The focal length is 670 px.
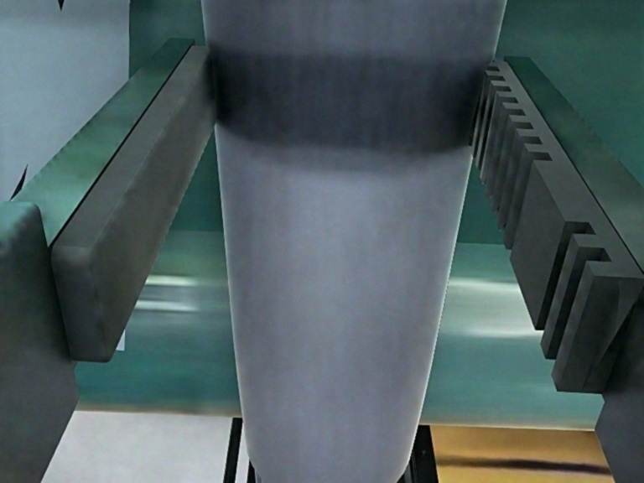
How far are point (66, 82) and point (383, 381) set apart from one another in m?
0.085

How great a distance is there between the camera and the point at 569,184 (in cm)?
6.2

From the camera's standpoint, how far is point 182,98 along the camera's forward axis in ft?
0.255

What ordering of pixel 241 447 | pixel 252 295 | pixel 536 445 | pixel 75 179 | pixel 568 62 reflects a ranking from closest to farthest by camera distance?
pixel 75 179 → pixel 252 295 → pixel 568 62 → pixel 536 445 → pixel 241 447

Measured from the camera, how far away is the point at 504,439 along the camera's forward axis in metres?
0.918

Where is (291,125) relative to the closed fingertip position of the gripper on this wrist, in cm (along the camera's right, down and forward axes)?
(-0.8, 0.7, -1.0)

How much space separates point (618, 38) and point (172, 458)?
53.19 inches

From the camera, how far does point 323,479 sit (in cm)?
14.5

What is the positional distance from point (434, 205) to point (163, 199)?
4.5cm

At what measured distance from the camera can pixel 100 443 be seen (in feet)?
4.333

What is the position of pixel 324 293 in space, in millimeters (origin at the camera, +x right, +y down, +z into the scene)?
(0, 8, 107)

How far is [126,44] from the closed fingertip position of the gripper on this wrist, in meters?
0.053

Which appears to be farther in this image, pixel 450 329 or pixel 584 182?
pixel 450 329

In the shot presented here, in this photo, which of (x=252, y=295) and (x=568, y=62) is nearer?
(x=252, y=295)

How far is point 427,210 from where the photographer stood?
10.0 centimetres

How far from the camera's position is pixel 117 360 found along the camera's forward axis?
7.40 inches

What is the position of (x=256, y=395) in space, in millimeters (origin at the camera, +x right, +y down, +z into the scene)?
(-13, 31, 136)

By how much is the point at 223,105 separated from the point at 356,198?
2.3 centimetres

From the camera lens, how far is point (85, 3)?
12.4 cm

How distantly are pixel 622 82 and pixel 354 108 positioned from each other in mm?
82

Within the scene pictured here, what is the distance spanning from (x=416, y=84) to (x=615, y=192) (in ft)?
0.104

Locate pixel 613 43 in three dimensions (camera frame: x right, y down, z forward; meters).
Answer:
(0.059, -0.040, 0.135)

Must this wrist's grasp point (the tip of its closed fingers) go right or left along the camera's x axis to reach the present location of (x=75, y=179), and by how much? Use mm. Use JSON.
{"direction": "left", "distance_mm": 25}

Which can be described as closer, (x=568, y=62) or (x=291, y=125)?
(x=291, y=125)

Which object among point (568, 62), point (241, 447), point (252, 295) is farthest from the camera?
point (241, 447)

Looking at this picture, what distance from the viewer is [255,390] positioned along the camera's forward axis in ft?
0.445

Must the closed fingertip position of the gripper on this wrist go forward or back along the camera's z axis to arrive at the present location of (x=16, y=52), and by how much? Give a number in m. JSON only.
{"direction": "forward", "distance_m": 0.030}
